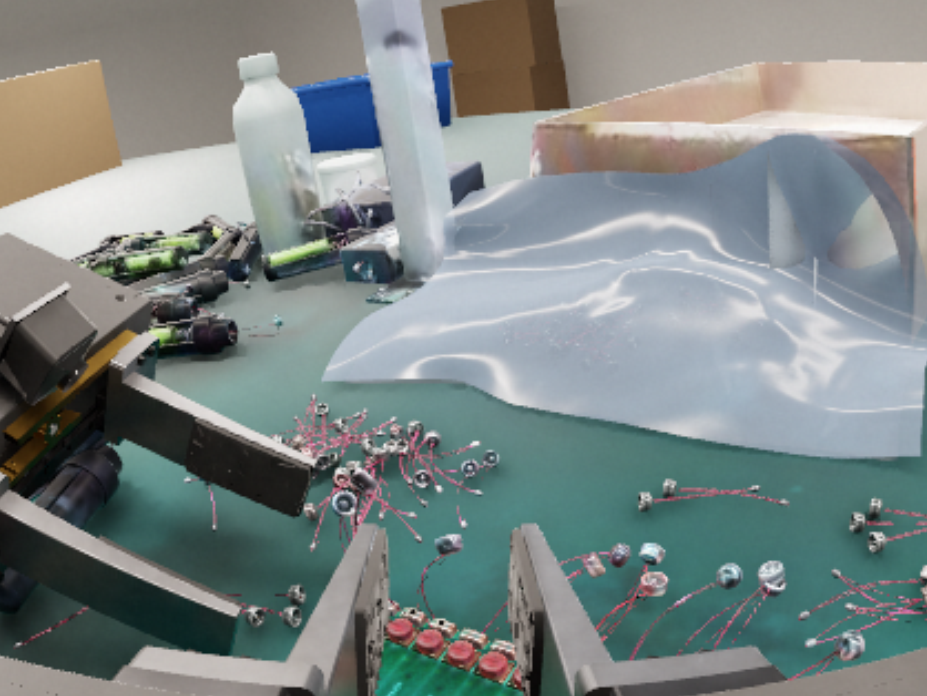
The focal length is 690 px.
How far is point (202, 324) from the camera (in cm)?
44.3
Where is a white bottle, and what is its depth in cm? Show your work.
Pixel: (278, 145)
Edges: (239, 159), (307, 145)
Span in pixels = √((307 − 239)² + (159 − 145)²) = 69 px
Physical span ≈ 6.2 cm
Depth = focal length × physical span / span in pixels = 690 × 6.2 / 69 = 62.0 cm
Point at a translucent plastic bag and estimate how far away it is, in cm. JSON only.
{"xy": [795, 329], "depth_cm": 30.8}
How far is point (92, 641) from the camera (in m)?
0.209
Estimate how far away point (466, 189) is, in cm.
70.9
